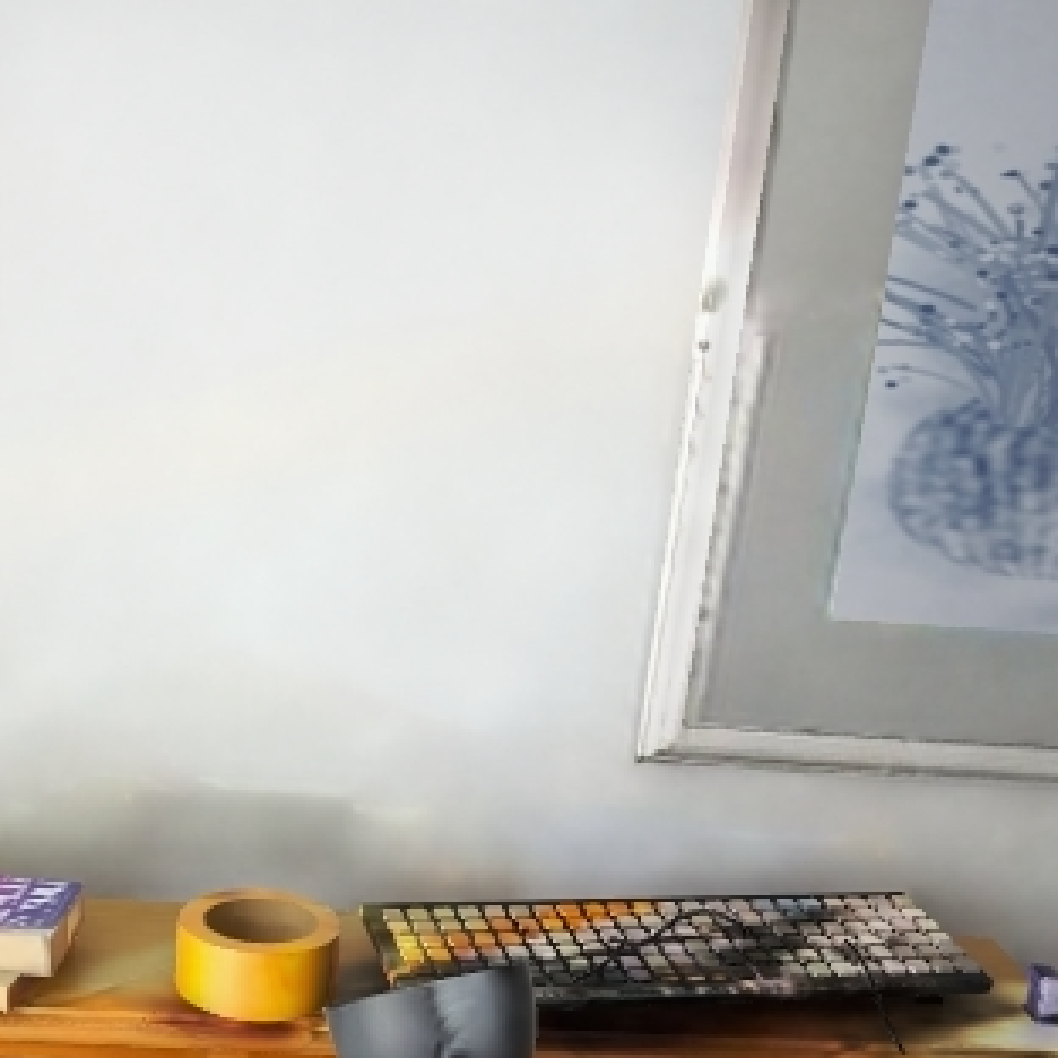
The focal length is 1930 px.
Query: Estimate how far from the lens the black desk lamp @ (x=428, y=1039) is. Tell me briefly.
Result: Depth: 1.08 meters.
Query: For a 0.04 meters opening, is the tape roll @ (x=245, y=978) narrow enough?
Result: No
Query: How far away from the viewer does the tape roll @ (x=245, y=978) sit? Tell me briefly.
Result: 1.26 meters from the camera.
